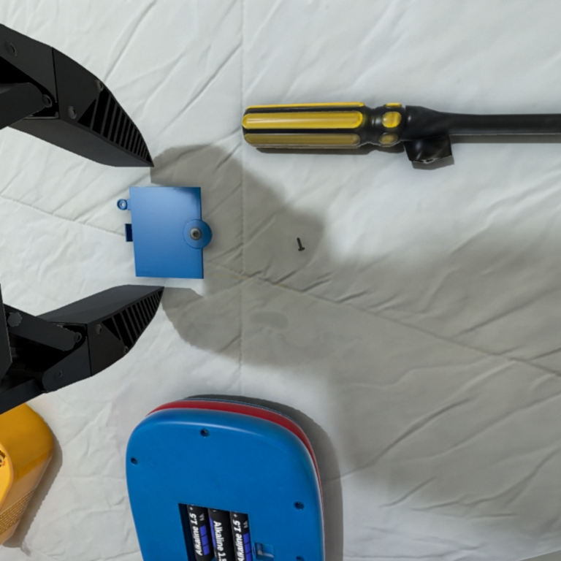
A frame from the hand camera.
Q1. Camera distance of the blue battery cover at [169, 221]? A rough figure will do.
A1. 18 cm

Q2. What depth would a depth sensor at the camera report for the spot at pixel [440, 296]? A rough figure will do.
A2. 15 cm

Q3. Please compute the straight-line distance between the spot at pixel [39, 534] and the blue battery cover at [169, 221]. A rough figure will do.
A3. 33 cm

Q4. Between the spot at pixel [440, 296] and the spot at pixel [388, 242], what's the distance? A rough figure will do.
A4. 4 cm

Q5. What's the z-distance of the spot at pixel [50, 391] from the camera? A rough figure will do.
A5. 10 cm

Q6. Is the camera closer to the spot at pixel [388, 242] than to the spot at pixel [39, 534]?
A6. Yep

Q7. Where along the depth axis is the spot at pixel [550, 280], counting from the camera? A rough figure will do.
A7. 14 cm

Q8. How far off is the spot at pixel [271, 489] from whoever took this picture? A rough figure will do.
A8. 16 cm

